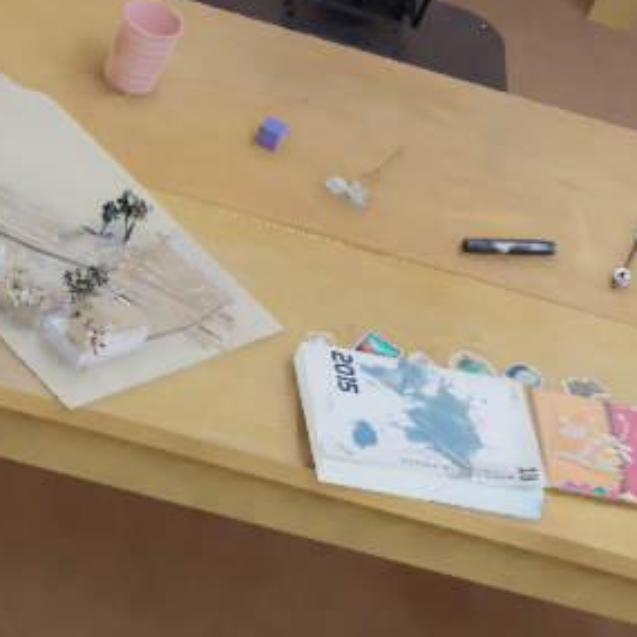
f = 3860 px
> Distance of the pink ribbed cup at (141, 65) from the lens?
1: 7.3 feet 2: 15.7 feet 3: 3.4 feet 4: 1.6 feet
2
> If I'm looking through this camera, how far away is the white book at (387, 416)?
1: 47.4 feet 2: 26.4 feet 3: 14.7 feet
3
> From the camera's point of view, is the point at (381, 356) more than 7 feet away?
1: No 2: Yes
2
> Let me know the depth of the point at (613, 445).
1: 8.8 feet 2: 15.1 feet
2
